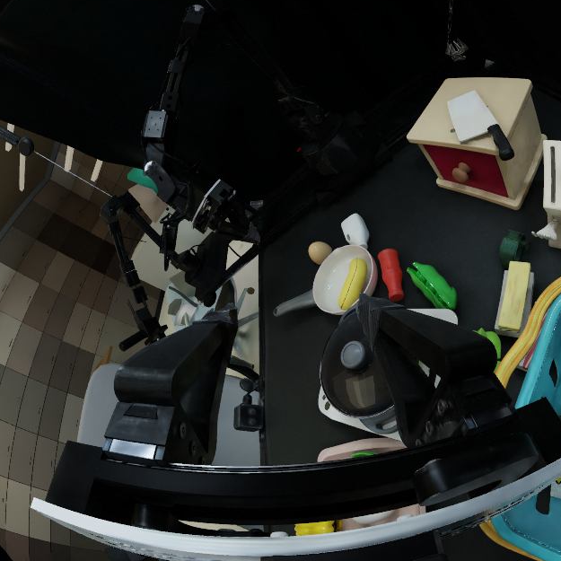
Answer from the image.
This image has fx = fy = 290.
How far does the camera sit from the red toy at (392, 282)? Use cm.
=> The depth at the red toy at (392, 282) is 37.3 centimetres.
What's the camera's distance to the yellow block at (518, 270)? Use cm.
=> Measured from the camera, the yellow block at (518, 270) is 23.5 centimetres away.
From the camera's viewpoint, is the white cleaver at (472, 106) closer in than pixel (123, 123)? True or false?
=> True
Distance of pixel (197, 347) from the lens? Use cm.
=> Pixel (197, 347) appears at a camera distance of 9.3 centimetres.
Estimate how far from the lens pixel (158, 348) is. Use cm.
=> From the viewpoint of this photo, pixel (158, 348) is 9.0 centimetres away.
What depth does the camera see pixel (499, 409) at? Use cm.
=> Along the camera's viewing axis, pixel (499, 409) is 5.9 centimetres out.
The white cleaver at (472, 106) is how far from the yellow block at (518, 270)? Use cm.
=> The segment joining the yellow block at (518, 270) and the white cleaver at (472, 106) has a length of 21.2 centimetres.
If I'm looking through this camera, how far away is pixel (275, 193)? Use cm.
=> From the viewpoint of this photo, pixel (275, 193) is 80.2 centimetres away.
